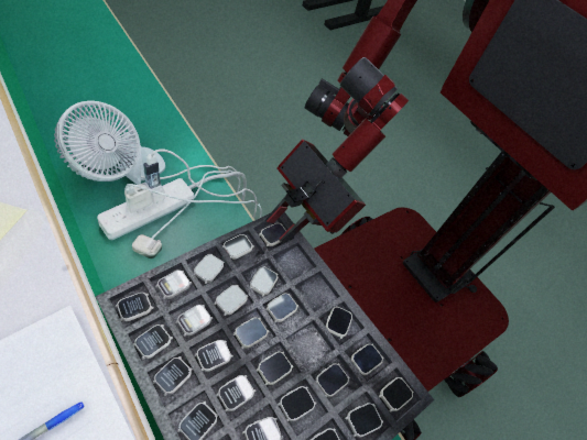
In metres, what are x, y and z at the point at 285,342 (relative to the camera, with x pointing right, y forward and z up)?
(-0.012, 0.683, -0.199)

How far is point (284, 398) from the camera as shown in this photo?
24.95 inches

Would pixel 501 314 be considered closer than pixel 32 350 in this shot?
No

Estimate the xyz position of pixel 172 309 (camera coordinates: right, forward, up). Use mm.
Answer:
(-196, 683, -145)

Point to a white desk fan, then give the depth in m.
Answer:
[93, 143], 0.820 m

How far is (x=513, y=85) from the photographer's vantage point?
2.146 feet

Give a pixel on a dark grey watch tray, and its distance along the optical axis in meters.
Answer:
(312, 316), 0.717 meters

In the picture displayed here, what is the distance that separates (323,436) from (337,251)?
81.9 centimetres

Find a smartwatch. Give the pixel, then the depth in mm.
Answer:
(270, 235), 797 mm

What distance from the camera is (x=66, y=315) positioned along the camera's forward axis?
46.5 cm

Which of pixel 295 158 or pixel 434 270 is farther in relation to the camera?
pixel 434 270

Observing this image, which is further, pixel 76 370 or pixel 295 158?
pixel 295 158

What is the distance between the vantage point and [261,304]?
0.714m

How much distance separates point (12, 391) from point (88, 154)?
1.598ft

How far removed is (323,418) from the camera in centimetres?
62.6

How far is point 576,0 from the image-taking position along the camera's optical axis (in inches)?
21.61

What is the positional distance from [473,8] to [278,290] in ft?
1.849

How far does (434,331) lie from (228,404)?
0.856 metres

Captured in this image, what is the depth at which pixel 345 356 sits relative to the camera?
2.252 feet

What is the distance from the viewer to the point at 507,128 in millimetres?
694
